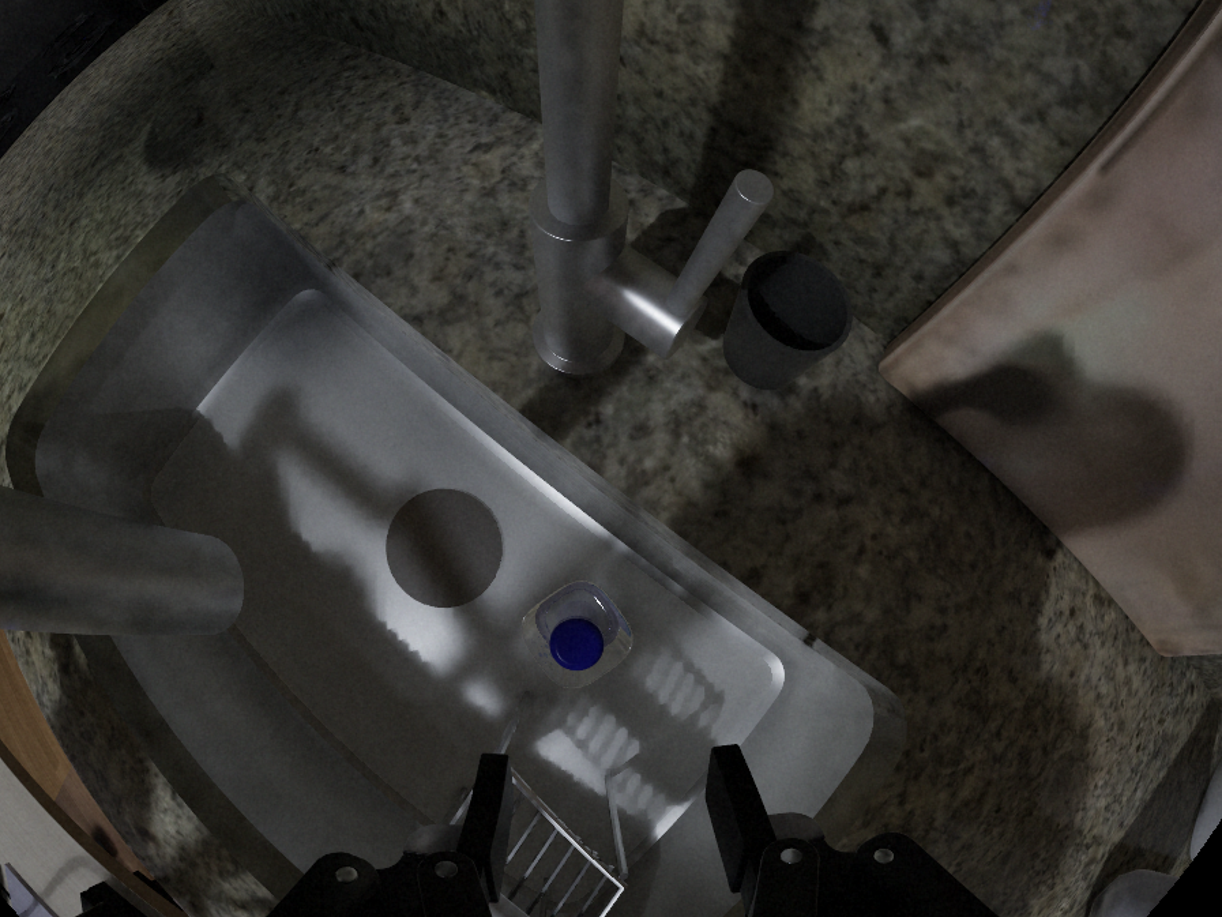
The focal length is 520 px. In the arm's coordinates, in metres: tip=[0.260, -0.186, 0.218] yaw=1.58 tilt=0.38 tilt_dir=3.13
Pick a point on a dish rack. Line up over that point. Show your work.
Dish rack: at (612, 875)
Going straight down, the gripper lands at: (592, 667)
Offset right in the picture ≈ 0.010 m
Offset up in the picture ≈ -0.127 m
Picture right, in the arm's axes = (cos(yaw), sin(yaw)) = (cos(1.58), sin(1.58)) = (-0.009, 1.000)
Picture up, in the arm's axes = (-sin(yaw), cos(yaw)) = (-1.000, -0.009)
Move = offset right × picture right + offset up × picture up = 0.010 × (-0.009, 1.000) + (-0.127) × (-1.000, -0.009) = (0.127, 0.011) m
Target = tip + move = (0.260, -0.186) + (0.127, 0.011) = (0.387, -0.175) m
Length of the move = √(0.127² + 0.011²) = 0.127 m
Lined up to begin with (within 0.02 m)? 0.127 ≥ 0.02, so no
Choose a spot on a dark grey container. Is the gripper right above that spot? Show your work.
Dark grey container: at (789, 316)
Going straight down, the gripper lands at: (592, 667)
Offset right in the picture ≈ 0.110 m
Offset up in the picture ≈ 0.193 m
Picture right, in the arm's axes = (cos(yaw), sin(yaw)) = (cos(1.58), sin(1.58)) = (-0.009, 1.000)
Picture up, in the arm's axes = (-sin(yaw), cos(yaw)) = (-1.000, -0.009)
Move = offset right × picture right + offset up × picture up = 0.110 × (-0.009, 1.000) + 0.193 × (-1.000, -0.009) = (-0.194, 0.108) m
Target = tip + move = (0.260, -0.186) + (-0.194, 0.108) = (0.066, -0.078) m
Length of the move = √((-0.194)² + 0.108²) = 0.222 m
Lined up (within 0.02 m)? 0.222 ≥ 0.02, so no
